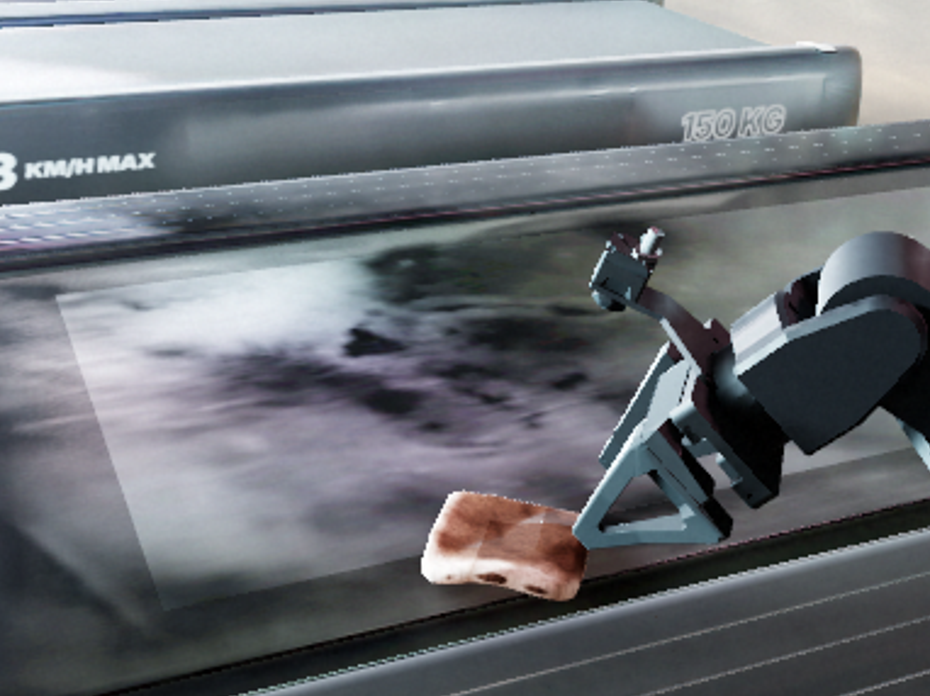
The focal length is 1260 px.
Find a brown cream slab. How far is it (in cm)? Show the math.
Pixel: (544, 556)
Edges: (431, 534), (586, 556)
Apparent size = sqrt((586 - 431)^2 + (556 - 534)^2) = 157 px
True size: about 9.0 cm
Depth = focal length * true size / apparent size = 1260 * 9.0 / 157 = 72.2 cm
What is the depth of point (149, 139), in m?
1.708
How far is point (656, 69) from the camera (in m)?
1.979
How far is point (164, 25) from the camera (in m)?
2.238
